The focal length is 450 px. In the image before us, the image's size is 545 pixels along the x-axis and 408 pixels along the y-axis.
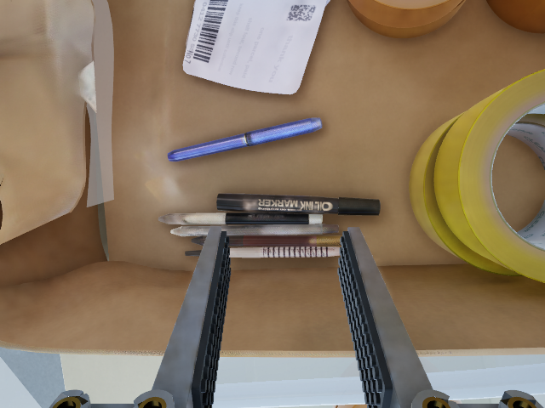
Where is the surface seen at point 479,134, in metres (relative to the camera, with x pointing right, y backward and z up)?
(0.113, -0.246, 0.038)

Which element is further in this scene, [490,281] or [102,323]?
[490,281]

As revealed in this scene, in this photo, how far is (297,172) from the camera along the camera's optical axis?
1.244 feet

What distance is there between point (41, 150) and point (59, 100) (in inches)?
1.48

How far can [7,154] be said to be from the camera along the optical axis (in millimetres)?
303

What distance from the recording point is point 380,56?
368mm

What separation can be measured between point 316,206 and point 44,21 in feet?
0.78

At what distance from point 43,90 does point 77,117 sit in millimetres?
28

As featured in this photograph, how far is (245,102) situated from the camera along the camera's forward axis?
0.38 metres

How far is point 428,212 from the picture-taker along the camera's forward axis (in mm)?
310

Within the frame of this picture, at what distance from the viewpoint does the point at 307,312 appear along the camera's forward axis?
0.829 feet

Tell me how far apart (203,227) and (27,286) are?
13.8cm

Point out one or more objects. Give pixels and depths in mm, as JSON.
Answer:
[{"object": "blue pen", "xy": [262, 138], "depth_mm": 371}, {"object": "black marker", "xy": [277, 202], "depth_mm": 366}, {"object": "grey pen", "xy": [270, 229], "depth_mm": 374}, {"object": "yellow tape roll", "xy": [475, 230], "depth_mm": 248}, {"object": "brown pen", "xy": [237, 242], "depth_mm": 378}]

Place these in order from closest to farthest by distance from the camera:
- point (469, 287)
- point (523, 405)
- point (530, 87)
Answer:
point (523, 405) → point (530, 87) → point (469, 287)

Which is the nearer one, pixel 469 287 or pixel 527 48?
pixel 469 287

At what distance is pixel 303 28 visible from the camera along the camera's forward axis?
0.36 metres

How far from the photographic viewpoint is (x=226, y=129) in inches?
15.19

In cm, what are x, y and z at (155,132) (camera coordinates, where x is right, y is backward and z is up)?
(-10.3, -39.4, 6.3)
